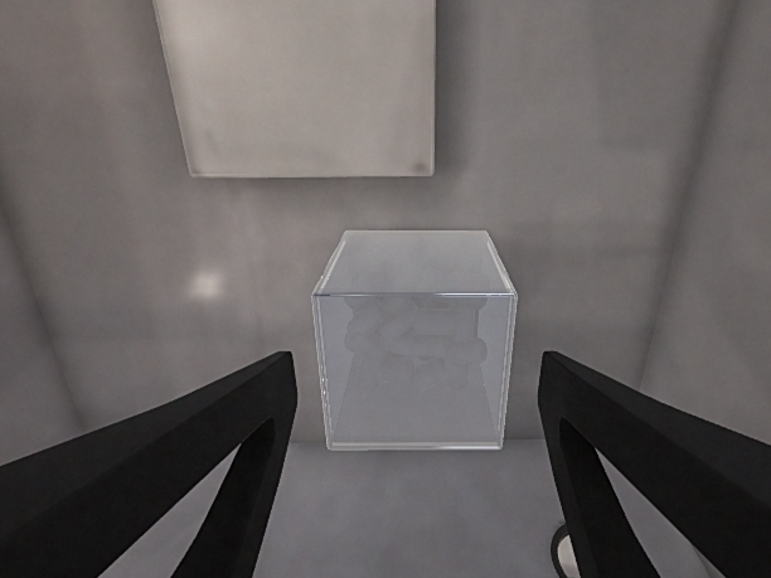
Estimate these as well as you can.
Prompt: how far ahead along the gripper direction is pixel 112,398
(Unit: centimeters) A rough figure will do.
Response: 4

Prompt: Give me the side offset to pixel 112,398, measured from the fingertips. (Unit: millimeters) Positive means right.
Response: -108

